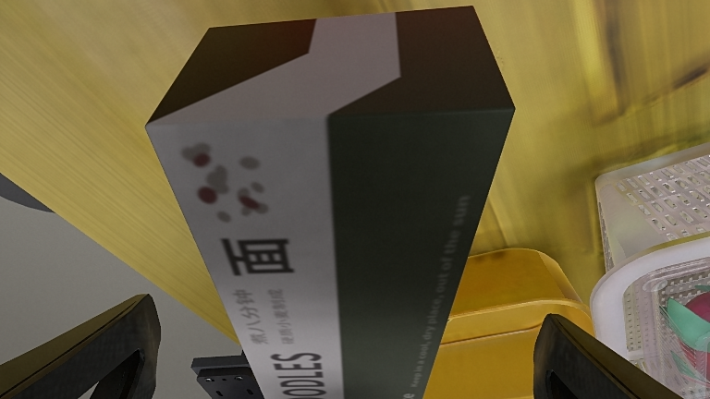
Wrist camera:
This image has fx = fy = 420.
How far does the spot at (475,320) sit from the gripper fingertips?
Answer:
Approximately 0.358 m.
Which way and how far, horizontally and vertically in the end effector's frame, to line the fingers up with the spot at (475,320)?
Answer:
0.118 m right and 0.239 m down.
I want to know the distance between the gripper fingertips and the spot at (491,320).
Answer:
Approximately 0.363 m.
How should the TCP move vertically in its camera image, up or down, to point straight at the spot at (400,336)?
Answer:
Down.
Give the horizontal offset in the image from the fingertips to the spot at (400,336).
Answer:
0.015 m right.
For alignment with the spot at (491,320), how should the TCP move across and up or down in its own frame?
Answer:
0.133 m right and 0.239 m down.
